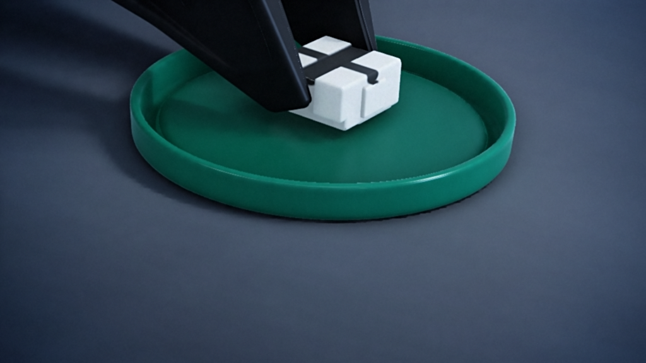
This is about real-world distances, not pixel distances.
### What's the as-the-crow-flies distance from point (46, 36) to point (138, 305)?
about 0.141 meters

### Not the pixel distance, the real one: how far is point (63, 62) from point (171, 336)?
about 0.134 meters

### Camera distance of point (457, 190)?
about 0.318 meters

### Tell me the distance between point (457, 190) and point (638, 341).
about 0.060 meters

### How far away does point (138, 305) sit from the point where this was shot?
about 0.277 meters

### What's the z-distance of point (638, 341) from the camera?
about 0.274 meters

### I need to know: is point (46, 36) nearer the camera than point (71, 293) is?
no

